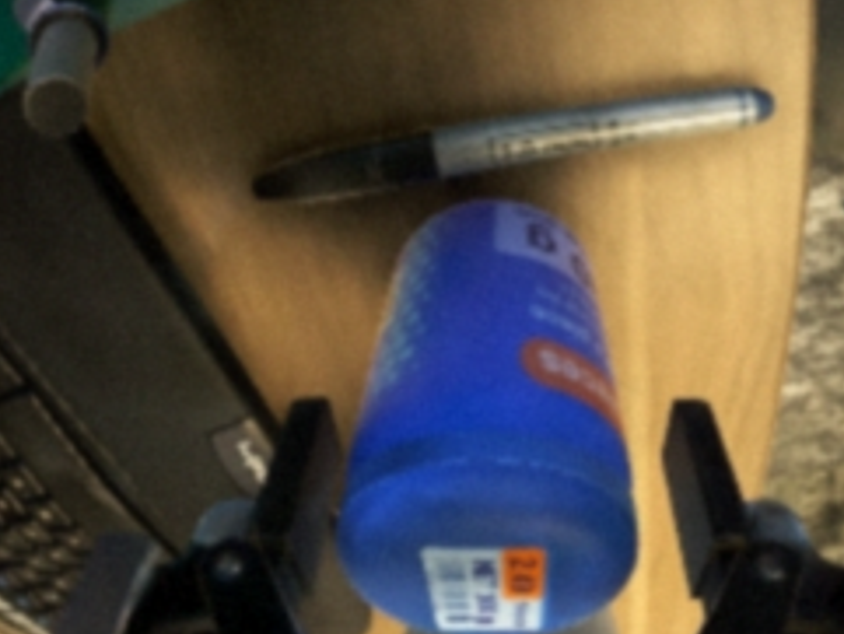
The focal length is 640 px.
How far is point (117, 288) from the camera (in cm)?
16.6
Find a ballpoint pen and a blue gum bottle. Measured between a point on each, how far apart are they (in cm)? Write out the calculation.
Ballpoint pen: pixel (47, 12), depth: about 4.5 cm
Blue gum bottle: pixel (499, 548), depth: about 9.4 cm
Difference across the image: about 7.9 cm
Depth difference = 9.4 - 4.5 = 4.9 cm
Total distance = sqrt(difference across the image^2 + depth difference^2) = sqrt(7.9^2 + 4.9^2) = 9.3 cm
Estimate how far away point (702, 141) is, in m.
0.164
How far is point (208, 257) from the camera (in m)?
0.183
